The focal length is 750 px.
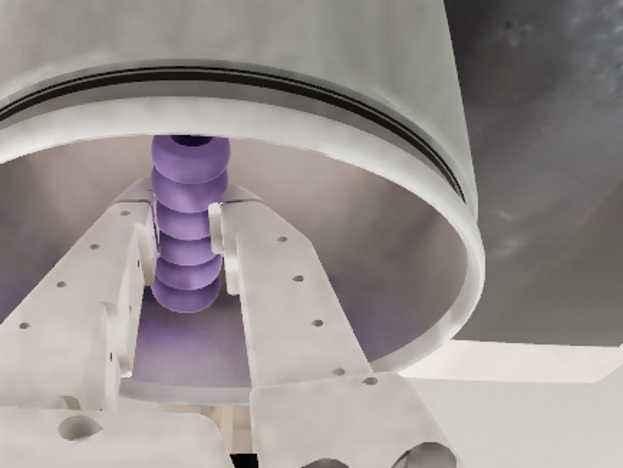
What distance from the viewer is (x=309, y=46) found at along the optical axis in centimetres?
8.7

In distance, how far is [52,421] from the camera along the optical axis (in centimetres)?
7.3

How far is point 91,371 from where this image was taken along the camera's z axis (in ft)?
0.314

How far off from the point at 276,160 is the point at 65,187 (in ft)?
0.168

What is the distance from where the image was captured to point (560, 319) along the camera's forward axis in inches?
13.92

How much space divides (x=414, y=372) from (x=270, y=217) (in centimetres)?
29.3

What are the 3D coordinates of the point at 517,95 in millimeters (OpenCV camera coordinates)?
(62, -40, 218)

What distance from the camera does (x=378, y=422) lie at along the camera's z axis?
0.074 meters

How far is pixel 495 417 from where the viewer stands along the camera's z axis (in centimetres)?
55.9

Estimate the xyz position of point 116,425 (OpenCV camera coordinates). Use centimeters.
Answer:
(-1.9, 2.0, 7.3)

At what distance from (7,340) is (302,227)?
0.080 meters

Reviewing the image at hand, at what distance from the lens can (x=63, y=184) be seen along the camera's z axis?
151mm

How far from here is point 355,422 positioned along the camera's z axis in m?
0.075

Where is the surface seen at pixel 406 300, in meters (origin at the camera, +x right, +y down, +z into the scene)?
(0.018, 0.012, 0.138)

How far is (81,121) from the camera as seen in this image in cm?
7.8
